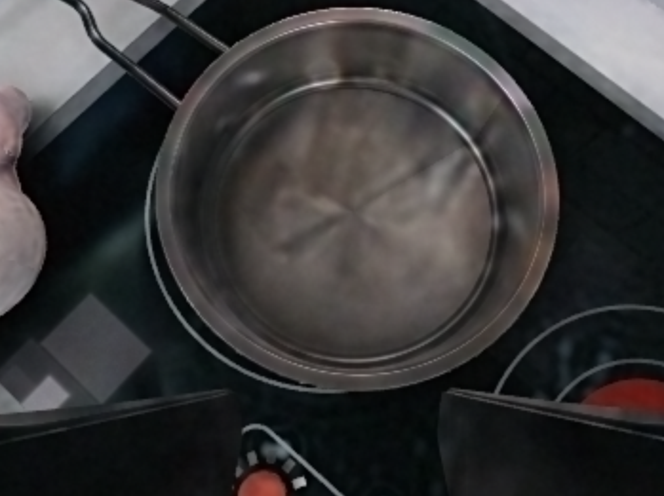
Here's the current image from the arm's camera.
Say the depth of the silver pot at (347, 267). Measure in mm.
151 mm or so.
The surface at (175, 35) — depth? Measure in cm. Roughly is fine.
Around 17 cm.
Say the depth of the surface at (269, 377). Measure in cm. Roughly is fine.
About 15 cm from the camera.
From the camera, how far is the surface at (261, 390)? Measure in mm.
Its depth is about 145 mm.
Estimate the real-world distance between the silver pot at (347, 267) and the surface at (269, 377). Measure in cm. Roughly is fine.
Close to 4 cm.
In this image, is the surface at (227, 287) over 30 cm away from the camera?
No.
